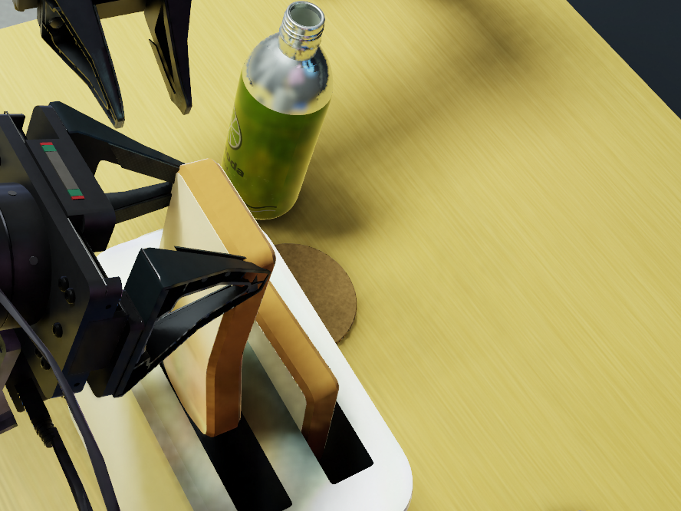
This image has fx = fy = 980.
Estimate the camera's range to pixel (669,22). [cm] -> approximately 143.7 cm
Pixel (447,354) is how far from the camera? [cm] -> approximately 78.3 cm
pixel (197,456) further from lens than pixel (440,297)
Return a boolean. -> false
How far is pixel (476,174) from me, looking through this camera? [cm] -> approximately 89.7 cm
What is the distance between the camera and pixel (414,262)? [cm] -> approximately 82.5 cm
Pixel (447,354) and pixel (414,262): distance? [cm] -> approximately 8.7 cm
